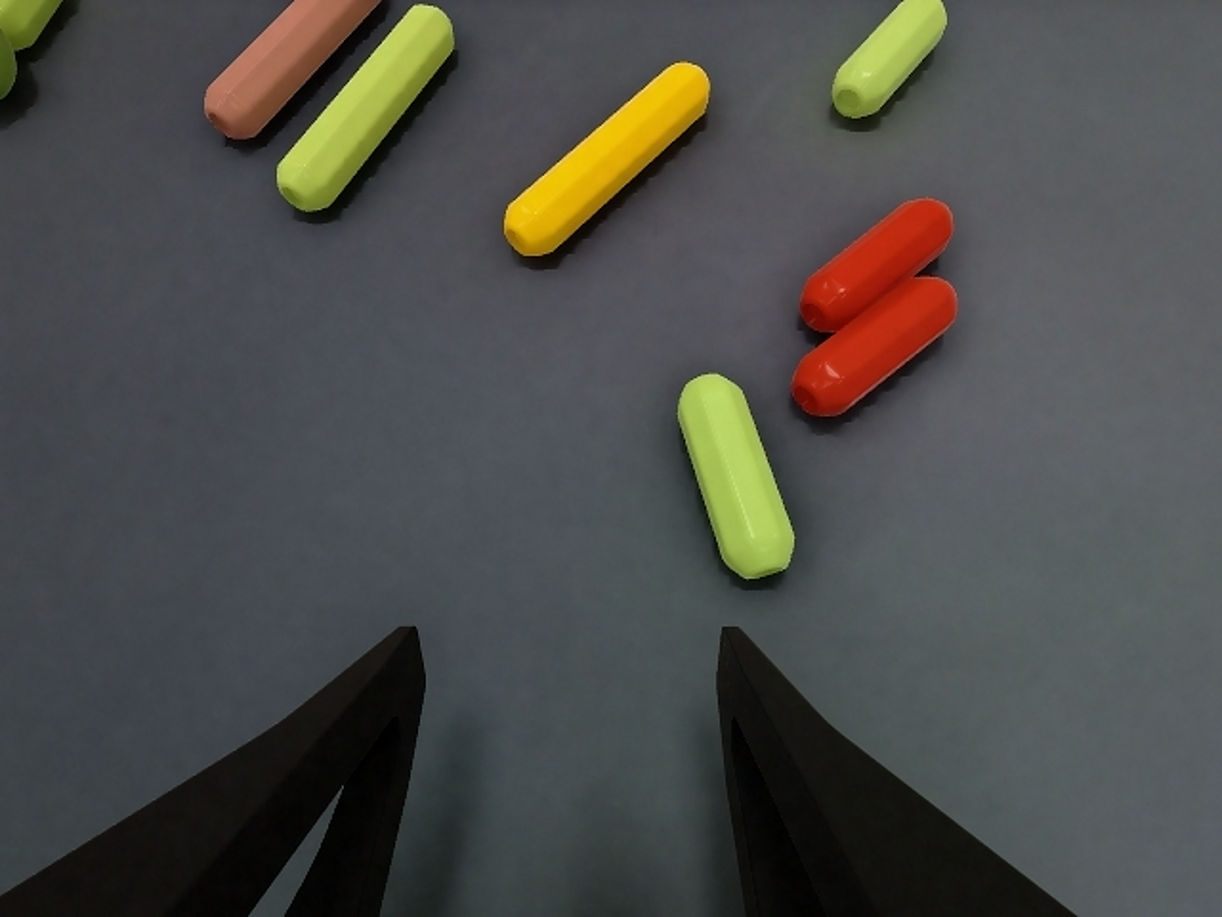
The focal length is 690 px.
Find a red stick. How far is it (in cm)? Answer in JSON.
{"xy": [913, 220], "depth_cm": 20.0}
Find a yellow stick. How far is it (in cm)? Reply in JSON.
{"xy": [665, 113], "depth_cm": 22.0}
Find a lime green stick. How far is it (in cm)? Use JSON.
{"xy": [701, 407], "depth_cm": 17.9}
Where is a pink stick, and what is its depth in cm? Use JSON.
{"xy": [281, 41], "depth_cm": 23.1}
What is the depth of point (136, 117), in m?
0.243
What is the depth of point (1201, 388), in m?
0.199
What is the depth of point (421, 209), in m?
0.226
